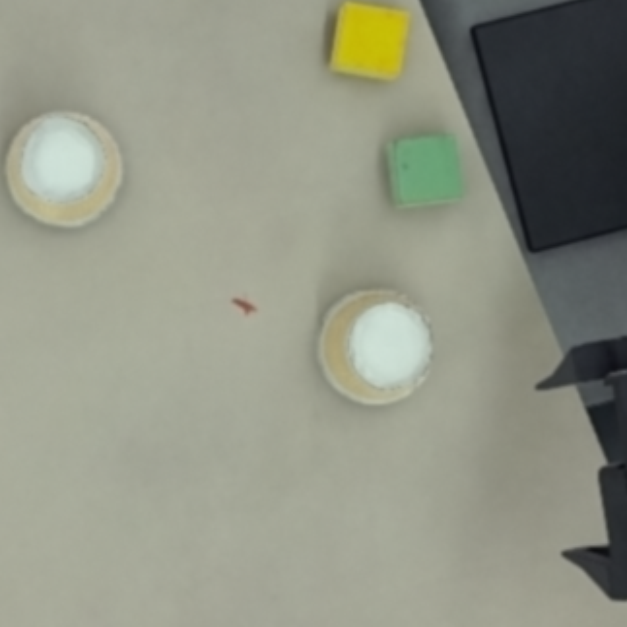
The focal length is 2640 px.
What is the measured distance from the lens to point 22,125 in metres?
1.602

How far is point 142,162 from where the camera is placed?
1.608 metres

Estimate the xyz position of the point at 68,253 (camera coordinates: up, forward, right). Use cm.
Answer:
(3.7, 160.3, -14.9)

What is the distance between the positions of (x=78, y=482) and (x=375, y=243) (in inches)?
9.14

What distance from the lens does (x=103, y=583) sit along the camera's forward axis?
160.3cm

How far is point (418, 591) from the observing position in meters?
1.618

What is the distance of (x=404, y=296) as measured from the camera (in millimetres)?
1617

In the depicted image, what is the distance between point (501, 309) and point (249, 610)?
9.44 inches

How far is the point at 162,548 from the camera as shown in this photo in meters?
1.606

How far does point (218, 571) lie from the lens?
5.276 feet

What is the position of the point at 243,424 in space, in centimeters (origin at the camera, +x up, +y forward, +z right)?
(-6.7, 161.1, -4.3)

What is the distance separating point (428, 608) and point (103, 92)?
372 mm

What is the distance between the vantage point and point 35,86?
5.259 feet

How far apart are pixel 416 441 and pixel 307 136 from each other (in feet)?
0.651
